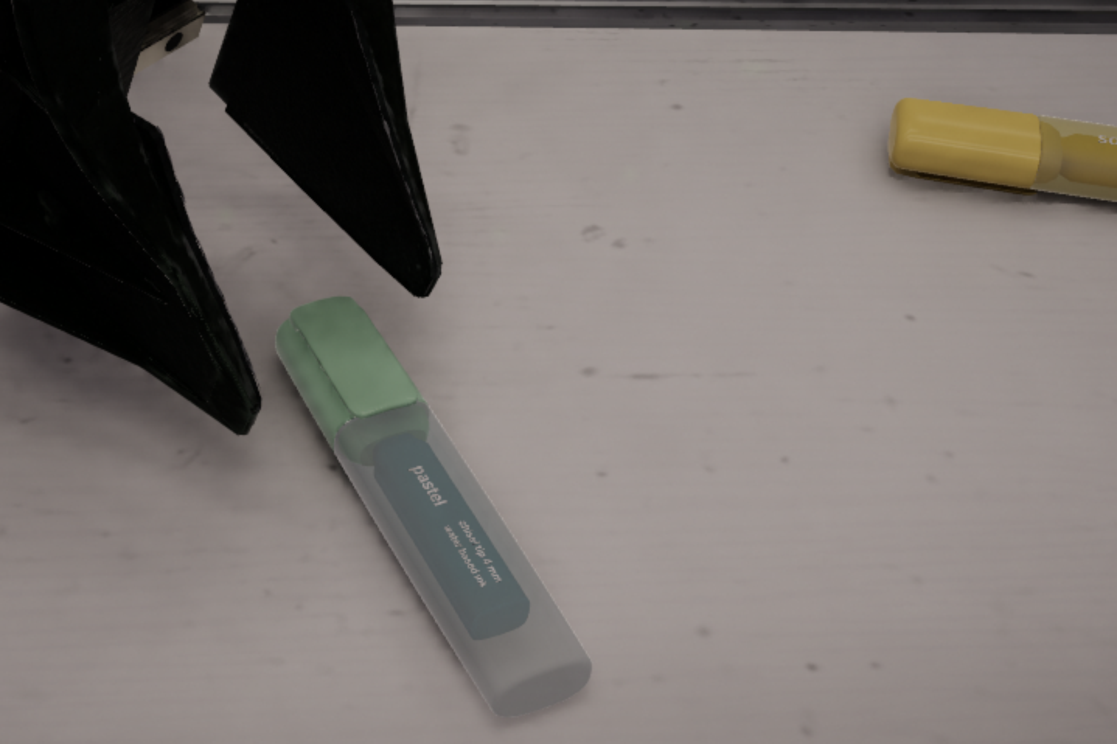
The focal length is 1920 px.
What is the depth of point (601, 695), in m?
0.406
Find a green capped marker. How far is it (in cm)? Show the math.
Pixel: (460, 561)
Edge pixels: (414, 587), (509, 528)
Apparent size = √((509 − 414)² + (587 − 528)²) = 112 px
True size ≈ 2.5 cm
Distance from the camera = focal length × true size / apparent size = 1920 × 2.5 / 112 = 42.9 cm
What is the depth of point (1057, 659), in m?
0.421
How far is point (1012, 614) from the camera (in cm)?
43.0
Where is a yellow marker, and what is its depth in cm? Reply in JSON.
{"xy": [1088, 160], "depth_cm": 53.2}
